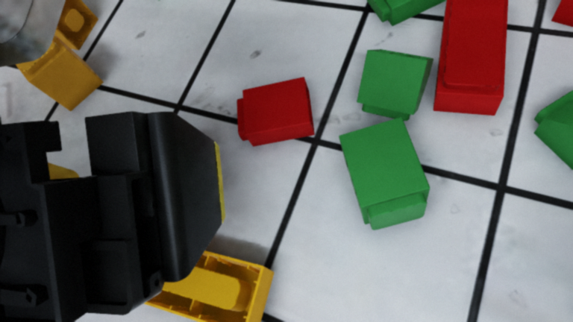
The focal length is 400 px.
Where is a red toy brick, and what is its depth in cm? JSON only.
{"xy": [479, 71], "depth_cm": 20.3}
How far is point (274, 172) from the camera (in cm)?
23.4
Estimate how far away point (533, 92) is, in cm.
21.7
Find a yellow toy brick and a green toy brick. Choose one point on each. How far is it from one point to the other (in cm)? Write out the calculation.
Yellow toy brick: pixel (71, 73), depth ≈ 27.4 cm
Green toy brick: pixel (377, 181), depth ≈ 18.5 cm
Offset across the image ≈ 20.1 cm
Depth offset = 27.4 - 18.5 = 8.9 cm
Total distance = √(offset across the image² + depth offset²) = √(20.1² + 8.9²) = 22.0 cm
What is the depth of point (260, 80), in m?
0.263
